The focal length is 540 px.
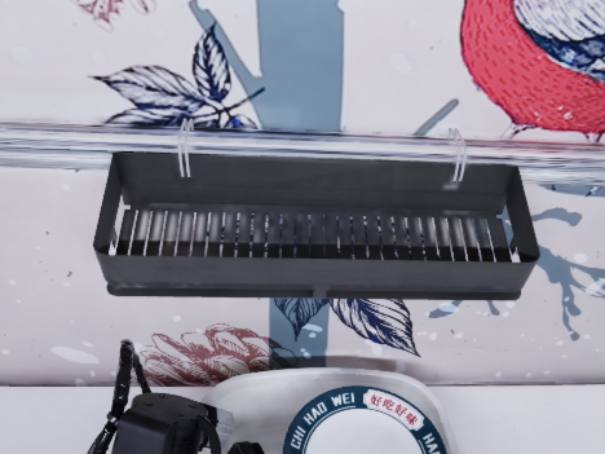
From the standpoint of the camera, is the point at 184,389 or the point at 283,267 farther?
the point at 184,389

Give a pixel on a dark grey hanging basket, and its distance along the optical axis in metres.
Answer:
[265, 278], 0.484 metres

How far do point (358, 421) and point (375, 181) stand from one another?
0.280 meters

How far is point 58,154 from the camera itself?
54.9 cm

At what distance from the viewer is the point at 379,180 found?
0.547 m

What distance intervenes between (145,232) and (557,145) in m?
0.434

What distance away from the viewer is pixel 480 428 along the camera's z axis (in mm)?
761

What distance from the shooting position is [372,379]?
724 millimetres

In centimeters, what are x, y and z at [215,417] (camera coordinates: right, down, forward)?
(-8.9, 19.5, 55.5)

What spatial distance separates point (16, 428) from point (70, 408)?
6.9 cm

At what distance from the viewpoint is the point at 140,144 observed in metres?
0.534

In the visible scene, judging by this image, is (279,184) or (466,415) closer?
(279,184)

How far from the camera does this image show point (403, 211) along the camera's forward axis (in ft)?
1.861

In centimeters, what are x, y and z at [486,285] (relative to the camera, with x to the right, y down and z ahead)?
(17.1, 5.4, 49.6)

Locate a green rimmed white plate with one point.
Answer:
(389,452)

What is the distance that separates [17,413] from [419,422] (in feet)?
1.805

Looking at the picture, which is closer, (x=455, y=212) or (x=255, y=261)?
(x=255, y=261)

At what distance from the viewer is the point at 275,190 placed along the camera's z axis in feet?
1.812

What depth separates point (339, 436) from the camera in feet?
1.978
